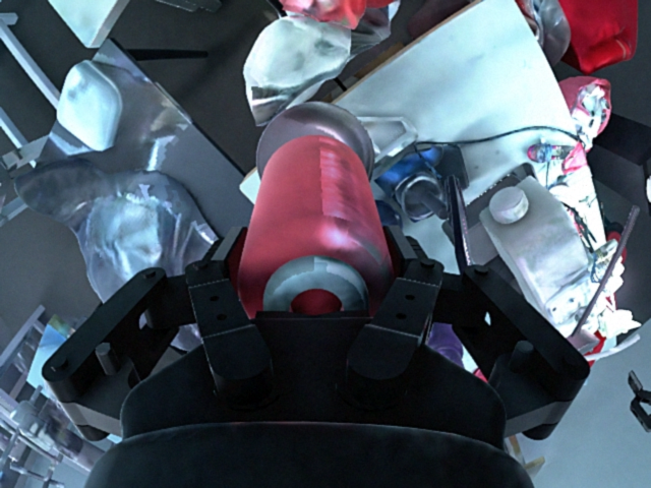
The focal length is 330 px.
Between the spot at [253, 262] and the black phone @ [462, 253], the lens is nearest to the spot at [253, 262].
As for the spot at [405, 172] and the spot at [273, 279], the farther away is the spot at [405, 172].
The camera sees the pale rounded case @ [87, 106] at a depth of 51.1 cm.
Along the camera's viewing axis, the spot at [210, 280] is 10.2 cm out.
